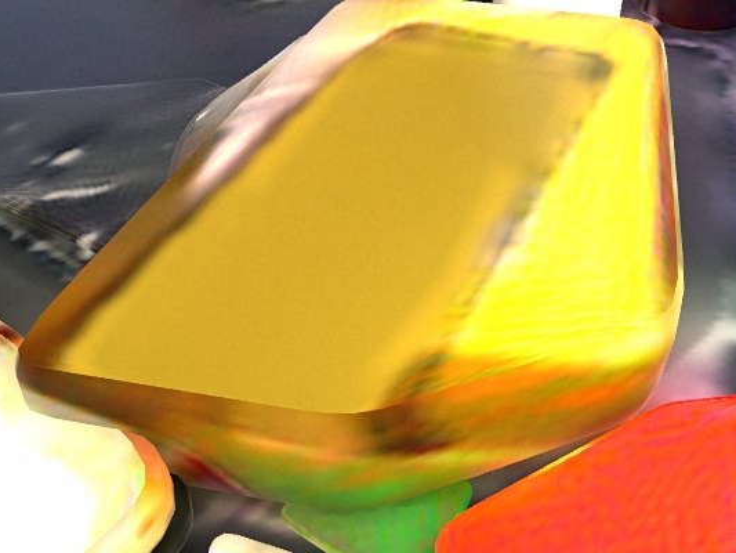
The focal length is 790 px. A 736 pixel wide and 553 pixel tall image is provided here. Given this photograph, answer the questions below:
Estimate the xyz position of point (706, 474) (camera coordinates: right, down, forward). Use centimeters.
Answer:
(7.5, 4.4, 17.2)

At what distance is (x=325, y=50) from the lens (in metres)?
0.27

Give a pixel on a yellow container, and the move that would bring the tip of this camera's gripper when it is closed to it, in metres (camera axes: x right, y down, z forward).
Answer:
[521, 174], offset (0.042, -0.055, 0.124)

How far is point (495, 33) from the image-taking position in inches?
10.66

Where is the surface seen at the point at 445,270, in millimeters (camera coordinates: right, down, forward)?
(18, -1, 187)

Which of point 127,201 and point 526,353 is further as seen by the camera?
point 127,201

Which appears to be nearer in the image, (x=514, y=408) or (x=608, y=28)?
(x=514, y=408)

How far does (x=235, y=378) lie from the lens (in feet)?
0.54

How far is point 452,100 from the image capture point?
0.24m

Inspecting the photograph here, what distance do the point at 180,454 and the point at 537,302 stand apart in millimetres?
87

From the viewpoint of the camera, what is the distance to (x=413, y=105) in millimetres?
239

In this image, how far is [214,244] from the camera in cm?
19.6

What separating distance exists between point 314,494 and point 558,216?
0.300 feet

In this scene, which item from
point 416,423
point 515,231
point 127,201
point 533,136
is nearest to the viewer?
point 416,423

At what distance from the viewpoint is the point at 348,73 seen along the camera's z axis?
0.25 m

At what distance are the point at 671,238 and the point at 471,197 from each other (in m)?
0.05

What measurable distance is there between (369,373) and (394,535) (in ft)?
0.13

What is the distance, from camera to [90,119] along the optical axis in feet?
0.99
